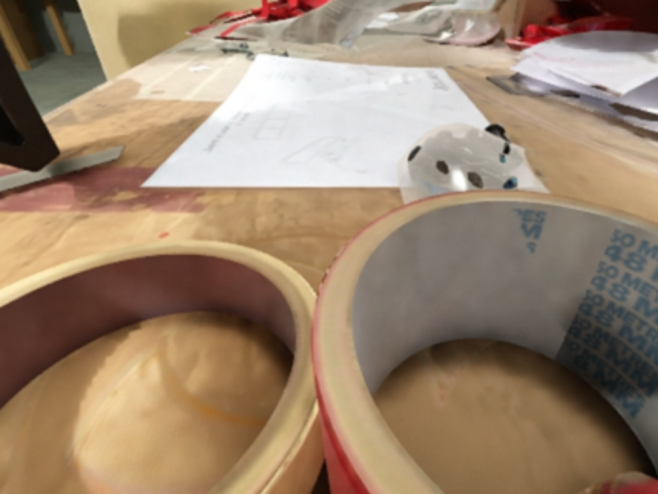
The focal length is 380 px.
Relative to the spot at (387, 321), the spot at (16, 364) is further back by 2.2 cm.
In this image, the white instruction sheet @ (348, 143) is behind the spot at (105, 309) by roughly 12.4 cm.
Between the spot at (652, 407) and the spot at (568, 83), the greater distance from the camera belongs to the spot at (568, 83).
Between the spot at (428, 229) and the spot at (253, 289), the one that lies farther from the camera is the spot at (253, 289).
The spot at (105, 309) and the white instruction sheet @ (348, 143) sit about 17.2 cm from each other.
